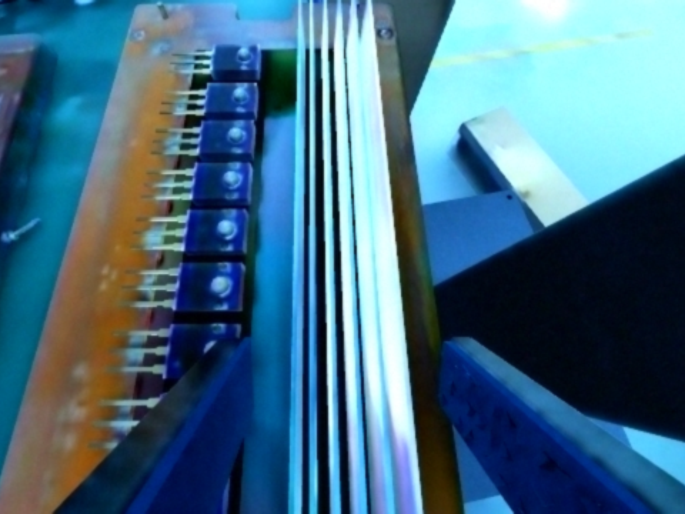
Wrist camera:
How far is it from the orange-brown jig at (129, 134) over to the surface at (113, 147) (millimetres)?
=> 8mm
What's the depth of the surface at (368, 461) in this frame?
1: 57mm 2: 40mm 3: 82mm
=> 3
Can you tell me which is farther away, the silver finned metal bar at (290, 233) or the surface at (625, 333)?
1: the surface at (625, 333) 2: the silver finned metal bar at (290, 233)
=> 1
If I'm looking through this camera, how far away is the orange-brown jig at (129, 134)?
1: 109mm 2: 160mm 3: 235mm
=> 1
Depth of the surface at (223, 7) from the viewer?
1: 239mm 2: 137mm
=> 2
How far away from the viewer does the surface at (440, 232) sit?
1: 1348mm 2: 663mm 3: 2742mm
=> 2
